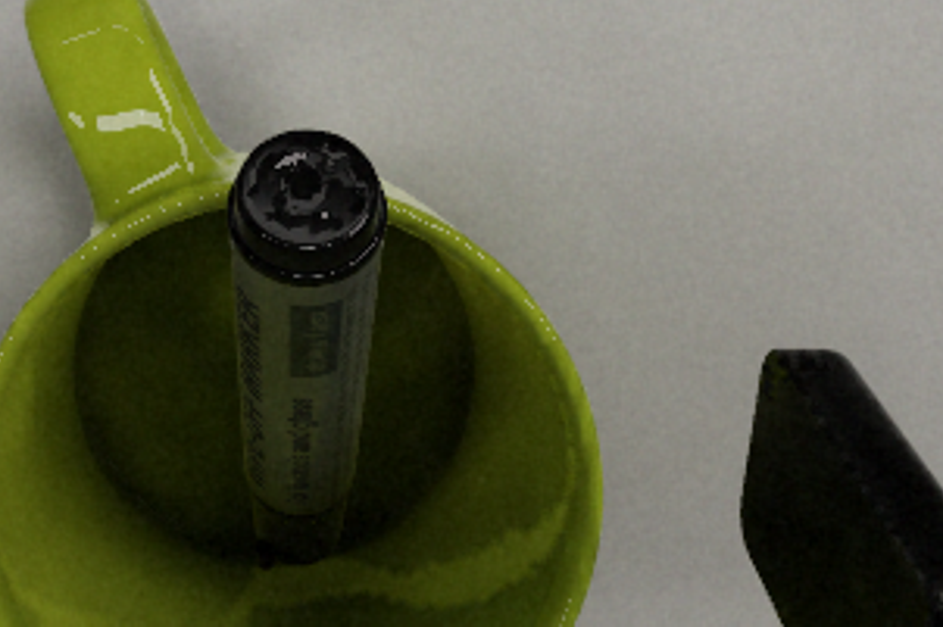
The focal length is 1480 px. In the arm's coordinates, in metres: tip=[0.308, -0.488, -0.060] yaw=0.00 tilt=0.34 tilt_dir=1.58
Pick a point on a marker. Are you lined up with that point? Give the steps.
Marker: pixel (291, 400)
Where the gripper would land: (292, 317)
Gap right in the picture ≈ 0.001 m
Gap up in the picture ≈ -0.015 m
Picture right, in the arm's axes = (cos(yaw), sin(yaw)) = (cos(0.00), sin(0.00)) = (1.000, 0.000)
Picture up, in the arm's axes = (-sin(yaw), cos(yaw)) = (0.000, 1.000)
Move = gap right × picture right + gap up × picture up = 0.001 × (1.000, 0.000) + (-0.015) × (0.000, 1.000) = (0.001, -0.015) m
Goal = tip + move = (0.308, -0.488) + (0.001, -0.015) = (0.309, -0.503) m
Distance to move = √(0.001² + (-0.015)²) = 0.015 m
Lined up (within 0.02 m)? 0.015 < 0.02, so yes
